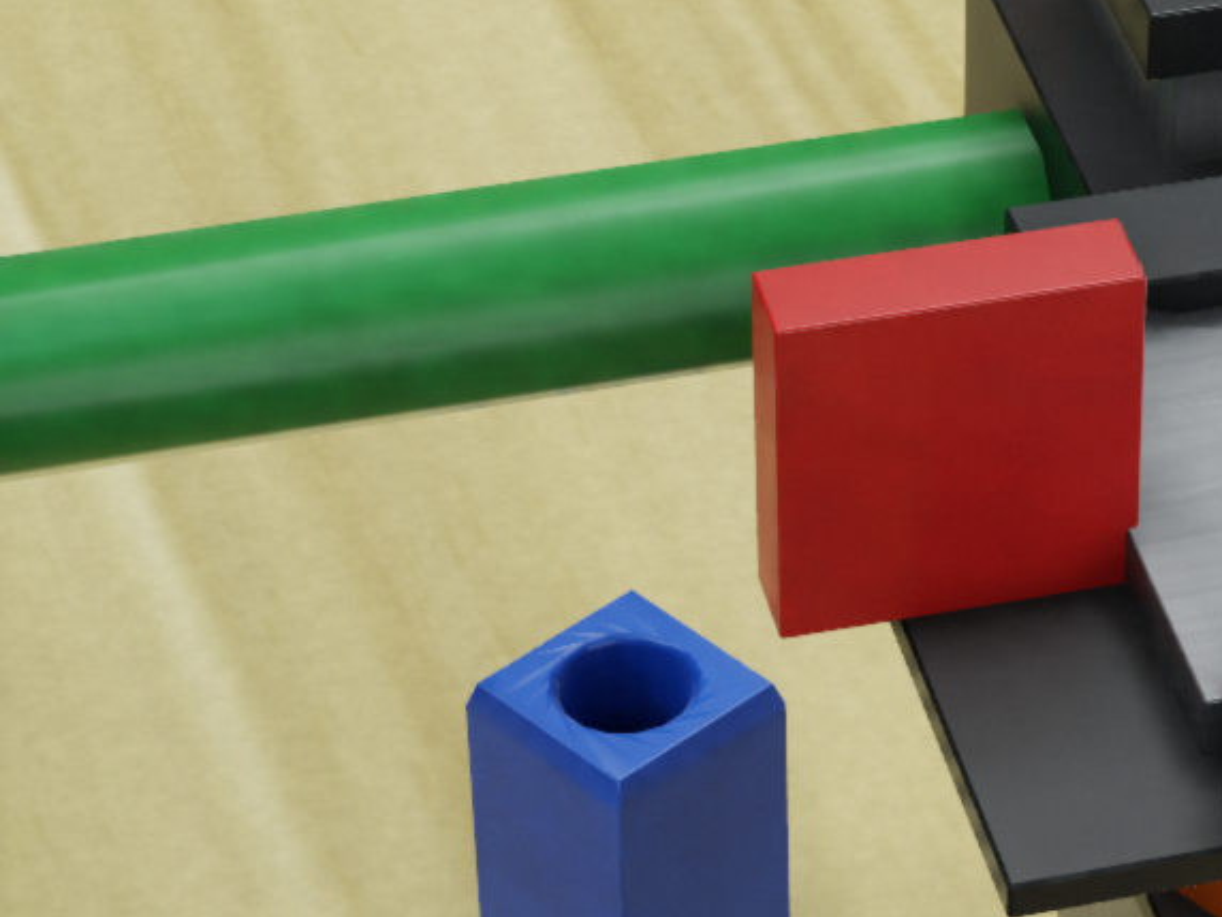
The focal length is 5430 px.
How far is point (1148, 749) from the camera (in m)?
0.357
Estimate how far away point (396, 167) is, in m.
0.723
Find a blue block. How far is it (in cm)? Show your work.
Location: (614, 871)
Edge pixels: (476, 863), (787, 842)
Span in the image = sqrt((787 - 476)^2 + (863 - 842)^2) = 312 px
Physical span: about 3.3 cm
Distance = focal length * physical span / span in the image = 5430 * 3.3 / 312 = 57.4 cm
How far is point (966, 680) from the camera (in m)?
0.362
